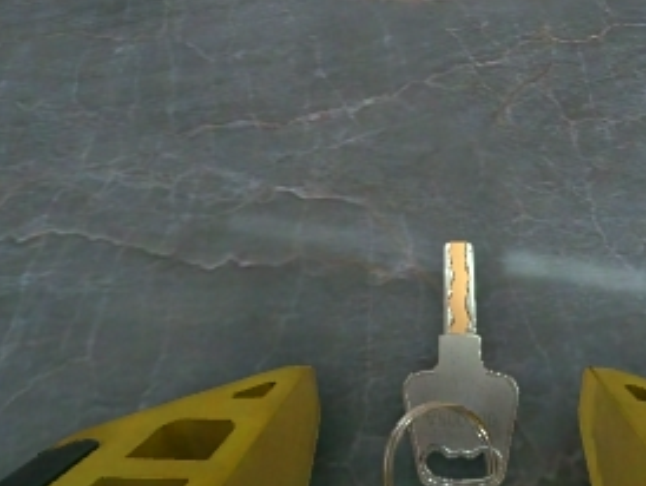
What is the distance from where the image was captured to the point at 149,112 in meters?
0.16

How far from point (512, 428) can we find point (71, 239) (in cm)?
11.3

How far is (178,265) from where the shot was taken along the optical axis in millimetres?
132

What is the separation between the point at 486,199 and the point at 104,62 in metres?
0.13

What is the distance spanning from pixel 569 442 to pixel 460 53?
4.35 inches

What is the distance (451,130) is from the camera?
13.5cm

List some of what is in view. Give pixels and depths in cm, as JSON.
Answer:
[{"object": "silver key", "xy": [446, 418], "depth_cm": 10.1}]

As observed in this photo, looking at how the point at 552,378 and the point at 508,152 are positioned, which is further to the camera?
the point at 508,152

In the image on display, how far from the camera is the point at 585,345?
10.3 centimetres

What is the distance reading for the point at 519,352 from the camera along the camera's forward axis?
10.5 cm

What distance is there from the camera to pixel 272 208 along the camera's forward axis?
0.442ft

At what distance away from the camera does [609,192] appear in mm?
117

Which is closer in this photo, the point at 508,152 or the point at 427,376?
the point at 427,376

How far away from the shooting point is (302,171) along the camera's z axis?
0.454 ft

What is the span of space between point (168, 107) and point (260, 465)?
4.51 inches

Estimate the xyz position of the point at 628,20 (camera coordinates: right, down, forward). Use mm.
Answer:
(97, -71, 142)

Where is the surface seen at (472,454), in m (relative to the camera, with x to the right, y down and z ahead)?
(0.029, 0.040, 0.097)
